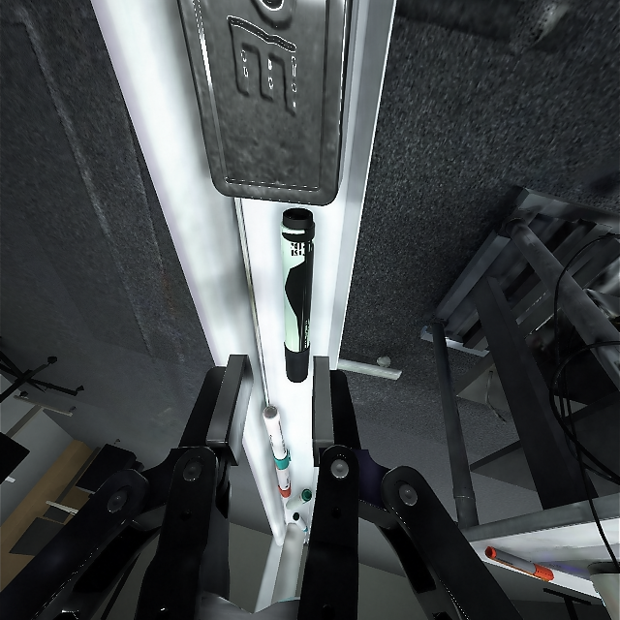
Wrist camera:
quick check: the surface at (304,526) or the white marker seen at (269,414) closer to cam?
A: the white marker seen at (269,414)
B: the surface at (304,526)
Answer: A
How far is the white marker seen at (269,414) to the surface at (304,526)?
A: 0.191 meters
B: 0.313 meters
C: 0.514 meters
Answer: C
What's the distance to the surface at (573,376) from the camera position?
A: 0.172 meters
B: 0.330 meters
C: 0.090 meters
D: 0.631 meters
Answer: D
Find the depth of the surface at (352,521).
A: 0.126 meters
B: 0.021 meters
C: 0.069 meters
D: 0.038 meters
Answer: C
